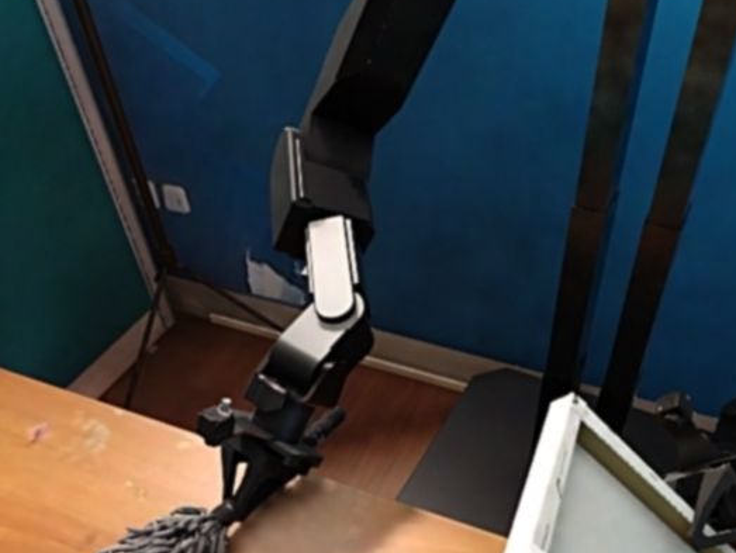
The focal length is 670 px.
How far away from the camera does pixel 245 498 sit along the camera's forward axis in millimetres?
664

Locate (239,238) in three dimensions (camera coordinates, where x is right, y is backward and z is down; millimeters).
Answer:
(-343, -1924, -80)

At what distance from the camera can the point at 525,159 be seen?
140.5cm

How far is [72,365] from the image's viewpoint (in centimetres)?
179.4

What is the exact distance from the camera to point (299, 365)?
2.191ft

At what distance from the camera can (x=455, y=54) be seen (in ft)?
4.456

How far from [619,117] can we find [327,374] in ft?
1.492

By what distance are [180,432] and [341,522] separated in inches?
9.65

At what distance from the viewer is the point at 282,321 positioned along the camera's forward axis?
2.036 meters

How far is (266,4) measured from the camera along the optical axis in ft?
4.891

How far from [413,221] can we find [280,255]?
442 mm

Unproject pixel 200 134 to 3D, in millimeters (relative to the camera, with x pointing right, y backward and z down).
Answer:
(-402, -1772, -324)

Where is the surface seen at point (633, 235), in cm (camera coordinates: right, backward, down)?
(55.5, -138.1, -7.1)

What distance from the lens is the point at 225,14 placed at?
1.549 m

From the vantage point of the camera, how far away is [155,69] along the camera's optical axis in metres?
1.722
